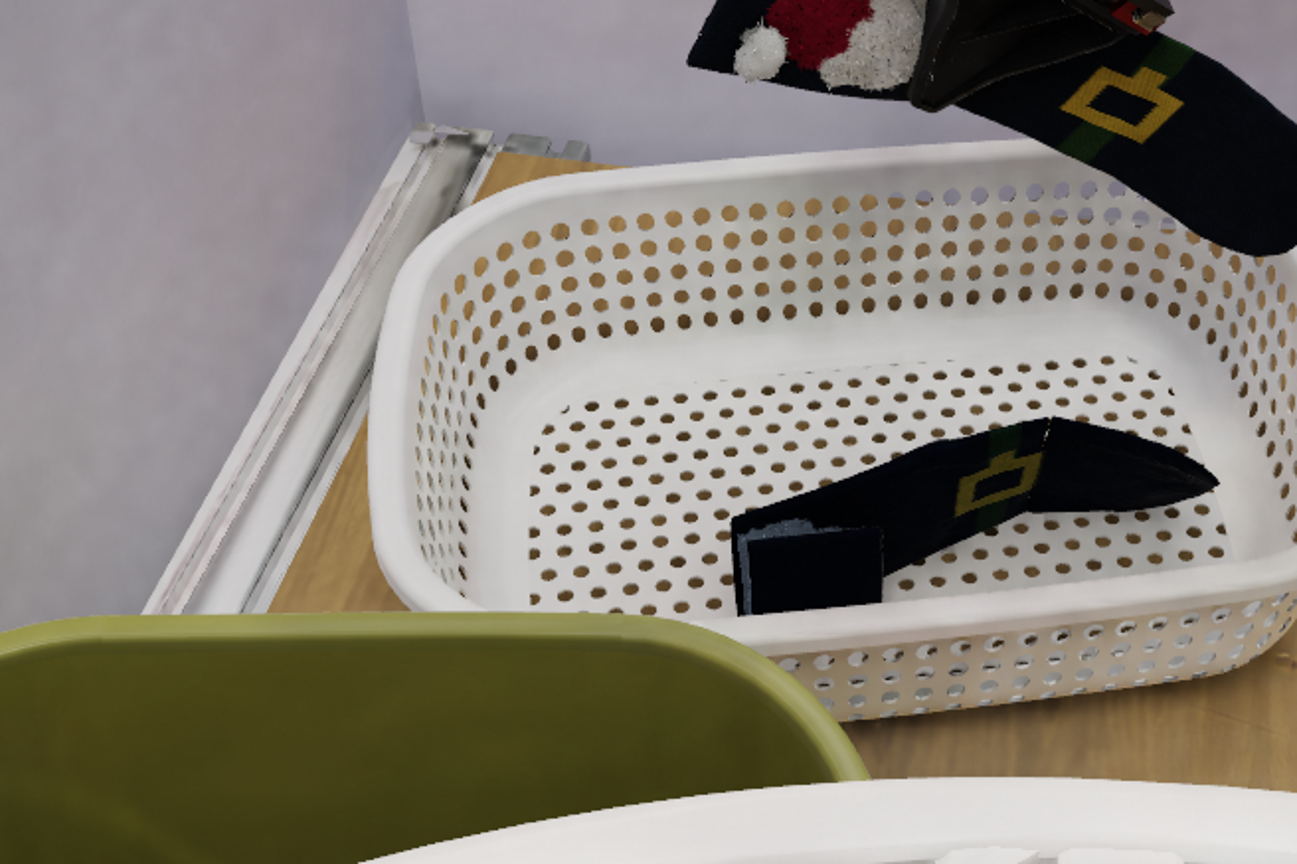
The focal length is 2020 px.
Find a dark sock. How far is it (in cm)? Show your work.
Position in the image: (932, 507)
Edges: (733, 579), (1149, 440)
Span in the image = sqrt((1149 - 733)^2 + (579 - 440)^2) = 439 px
Physical span ≈ 15.8 cm
Depth = focal length * physical span / span in the image = 2020 * 15.8 / 439 = 72.7 cm
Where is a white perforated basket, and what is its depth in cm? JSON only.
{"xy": [1033, 337], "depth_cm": 86.9}
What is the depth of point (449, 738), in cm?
55.6
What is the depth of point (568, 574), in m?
0.76
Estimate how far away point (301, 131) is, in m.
0.87
